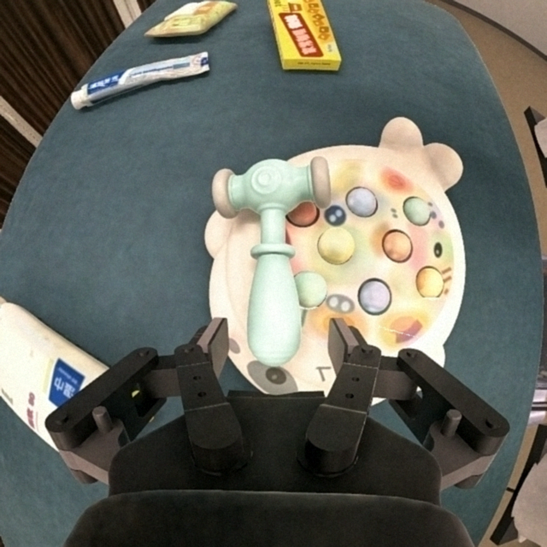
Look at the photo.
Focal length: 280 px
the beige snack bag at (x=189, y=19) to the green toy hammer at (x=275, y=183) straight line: 0.375 m
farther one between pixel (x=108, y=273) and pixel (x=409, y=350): pixel (x=108, y=273)
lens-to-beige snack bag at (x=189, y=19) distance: 0.275 m
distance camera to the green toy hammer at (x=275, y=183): 0.151 m
